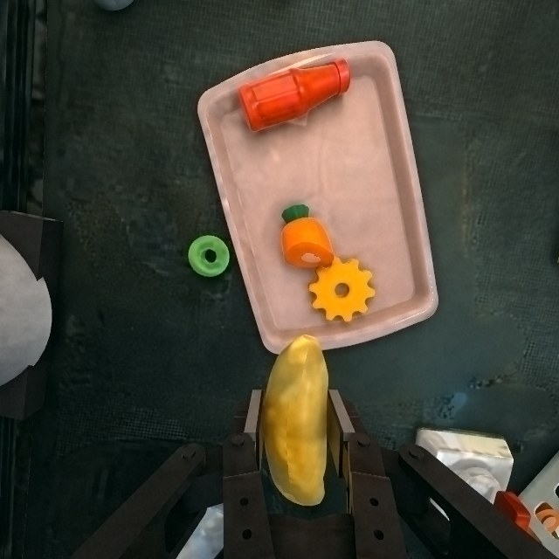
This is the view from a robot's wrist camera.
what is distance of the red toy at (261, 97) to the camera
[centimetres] Roughly 18 cm.
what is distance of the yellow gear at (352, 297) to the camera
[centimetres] Roughly 22 cm.
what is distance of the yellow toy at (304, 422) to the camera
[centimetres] Roughly 13 cm.
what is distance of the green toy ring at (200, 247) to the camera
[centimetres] Roughly 21 cm.
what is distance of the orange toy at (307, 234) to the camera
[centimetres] Roughly 18 cm.
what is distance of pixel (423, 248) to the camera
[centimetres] Roughly 21 cm.
